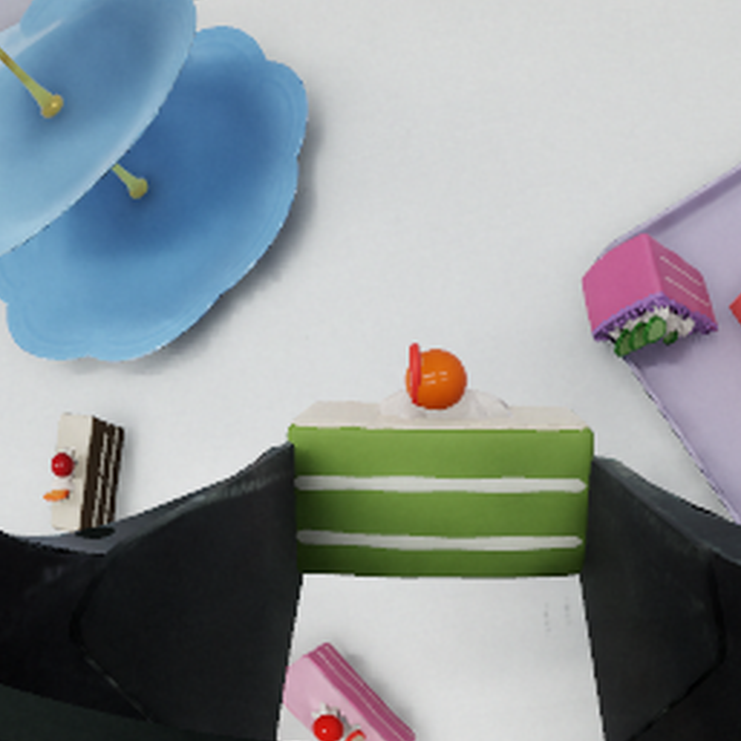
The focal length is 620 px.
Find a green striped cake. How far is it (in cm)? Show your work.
Position in the image: (361, 462)
Endpoints: (294, 461), (590, 461)
Apparent size = 590 - 294 = 296 px
Actual size ≈ 6.2 cm
Depth = focal length × actual size / apparent size = 620 × 6.2 / 296 = 13.0 cm
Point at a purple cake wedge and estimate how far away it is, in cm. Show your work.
Position in the image: (618, 286)
Endpoints: (628, 239), (657, 339)
Apparent size = √((657 - 628)² + (339 - 239)²) = 104 px
Actual size ≈ 4.8 cm
Depth = focal length × actual size / apparent size = 620 × 4.8 / 104 = 28.6 cm
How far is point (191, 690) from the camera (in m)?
0.070
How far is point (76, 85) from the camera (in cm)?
29.1
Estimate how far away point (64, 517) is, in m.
0.279
